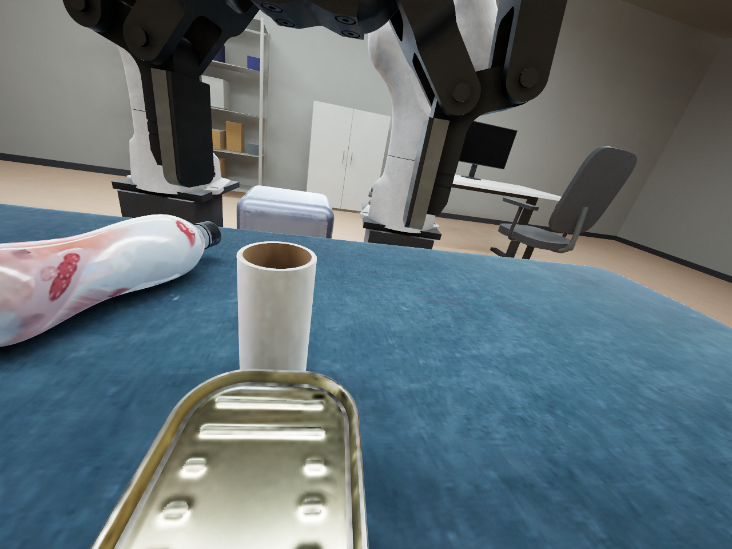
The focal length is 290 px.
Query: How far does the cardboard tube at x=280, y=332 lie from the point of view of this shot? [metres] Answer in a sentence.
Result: In camera coordinates, the cardboard tube at x=280, y=332 has a depth of 0.175 metres.
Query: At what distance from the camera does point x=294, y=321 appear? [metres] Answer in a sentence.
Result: Point x=294, y=321 sits 0.177 metres from the camera.
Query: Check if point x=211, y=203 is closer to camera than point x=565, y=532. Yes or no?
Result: no
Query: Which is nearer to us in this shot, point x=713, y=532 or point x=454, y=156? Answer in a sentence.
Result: Of point x=713, y=532 and point x=454, y=156, nearest the camera position is point x=454, y=156.
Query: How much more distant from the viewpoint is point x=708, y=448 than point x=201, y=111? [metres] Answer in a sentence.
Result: Depth-wise, point x=708, y=448 exceeds point x=201, y=111 by 0.111 metres.
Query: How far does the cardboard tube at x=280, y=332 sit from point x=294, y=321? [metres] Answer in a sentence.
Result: The 3D distance between point x=294, y=321 and the cardboard tube at x=280, y=332 comes to 0.011 metres.
